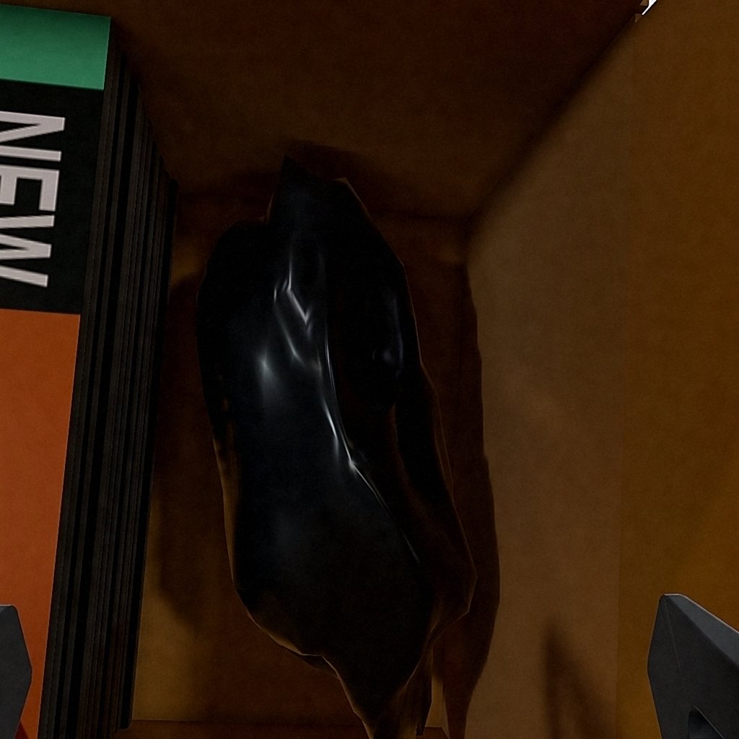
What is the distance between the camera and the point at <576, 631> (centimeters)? About 24.7 centimetres
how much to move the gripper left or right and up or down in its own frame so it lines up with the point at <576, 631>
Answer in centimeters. Right: 6.7 centimetres, down: 9.7 centimetres
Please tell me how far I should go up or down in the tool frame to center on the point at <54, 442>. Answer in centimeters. Down: 4.2 centimetres
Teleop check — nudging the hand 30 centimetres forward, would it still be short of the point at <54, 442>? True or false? False
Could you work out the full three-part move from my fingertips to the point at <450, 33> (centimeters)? Right: 2.7 centimetres, up: 6.7 centimetres, forward: 19.1 centimetres
